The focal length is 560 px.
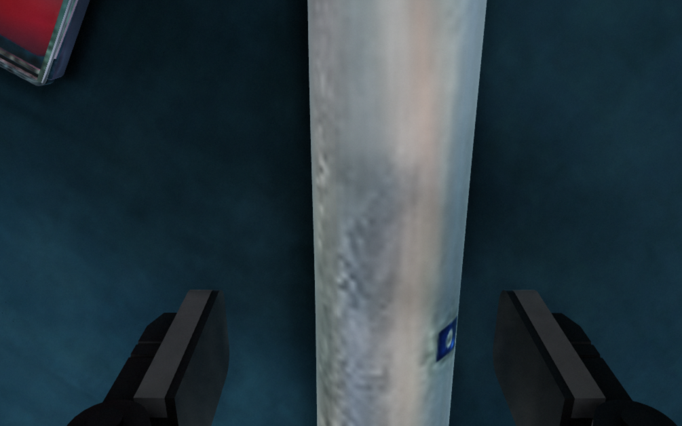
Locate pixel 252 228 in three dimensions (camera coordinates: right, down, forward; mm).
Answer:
(-25, 4, 159)

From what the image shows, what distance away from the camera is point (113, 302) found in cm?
16.9

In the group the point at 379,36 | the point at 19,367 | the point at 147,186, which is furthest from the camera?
the point at 19,367

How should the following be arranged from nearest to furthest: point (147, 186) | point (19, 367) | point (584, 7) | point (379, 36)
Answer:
1. point (379, 36)
2. point (584, 7)
3. point (147, 186)
4. point (19, 367)

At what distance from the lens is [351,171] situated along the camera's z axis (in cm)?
11.5

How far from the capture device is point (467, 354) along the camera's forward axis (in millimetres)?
173

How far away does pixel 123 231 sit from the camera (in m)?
0.160

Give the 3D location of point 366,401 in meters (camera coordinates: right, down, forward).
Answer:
(0.006, 0.046, 0.137)

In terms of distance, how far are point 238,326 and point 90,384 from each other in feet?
0.180

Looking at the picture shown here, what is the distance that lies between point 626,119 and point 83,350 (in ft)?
0.562

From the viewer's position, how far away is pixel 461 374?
0.577 ft

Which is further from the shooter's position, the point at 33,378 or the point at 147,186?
the point at 33,378

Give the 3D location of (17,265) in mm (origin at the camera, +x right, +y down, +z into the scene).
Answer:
(-95, 16, 165)

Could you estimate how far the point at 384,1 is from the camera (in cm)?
10.0

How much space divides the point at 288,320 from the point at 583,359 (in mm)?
90

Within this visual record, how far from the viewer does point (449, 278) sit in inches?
5.09

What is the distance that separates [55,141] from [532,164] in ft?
0.419

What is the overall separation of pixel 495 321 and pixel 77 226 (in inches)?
4.93

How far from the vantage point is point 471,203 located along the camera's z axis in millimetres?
154

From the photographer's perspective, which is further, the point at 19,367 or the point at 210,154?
the point at 19,367

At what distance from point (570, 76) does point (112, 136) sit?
0.119 meters

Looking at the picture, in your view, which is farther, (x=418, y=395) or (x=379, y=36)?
(x=418, y=395)

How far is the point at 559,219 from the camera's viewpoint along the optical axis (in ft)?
0.508
